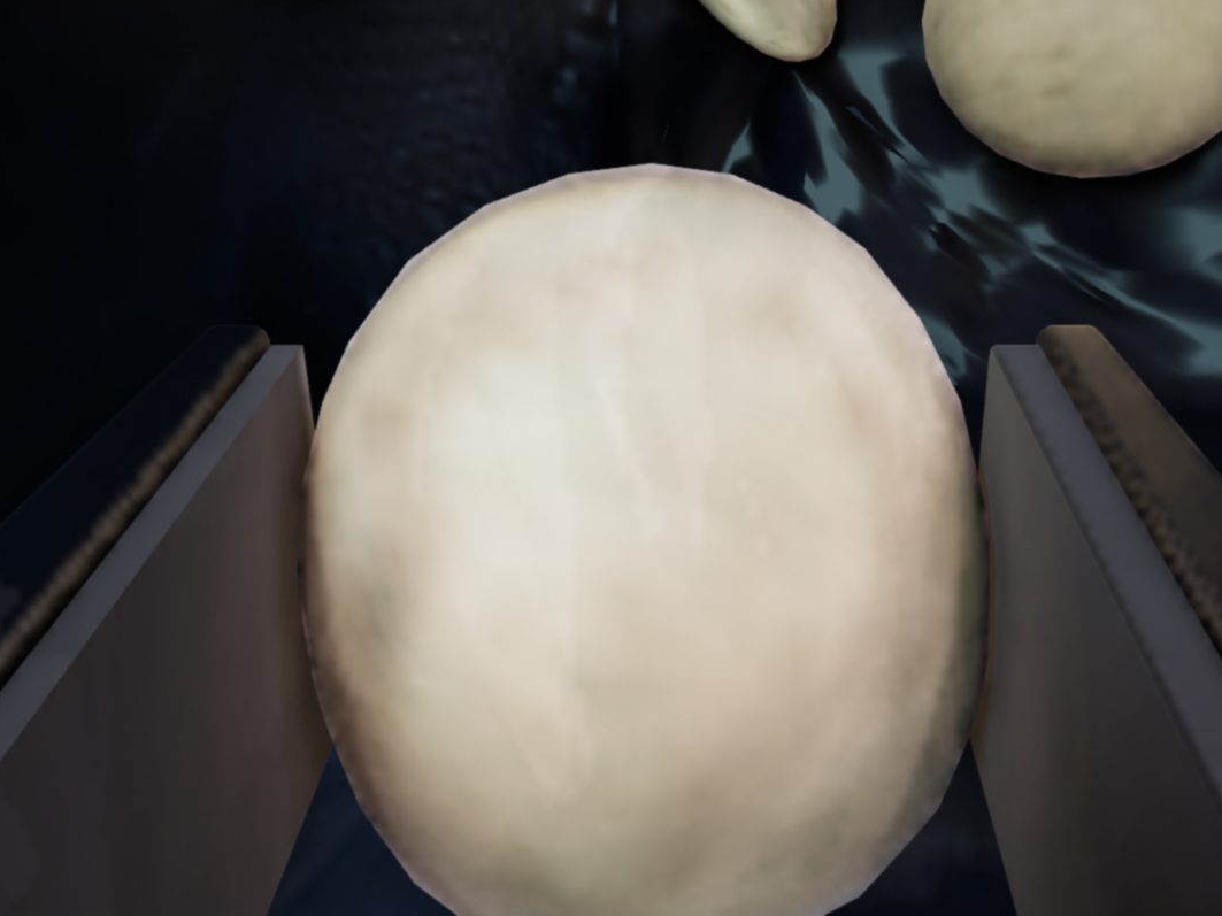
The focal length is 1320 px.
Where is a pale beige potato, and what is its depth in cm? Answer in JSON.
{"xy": [577, 677], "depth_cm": 7.1}
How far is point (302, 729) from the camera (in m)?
0.085
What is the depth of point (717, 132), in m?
0.186
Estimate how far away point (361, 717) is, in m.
0.076
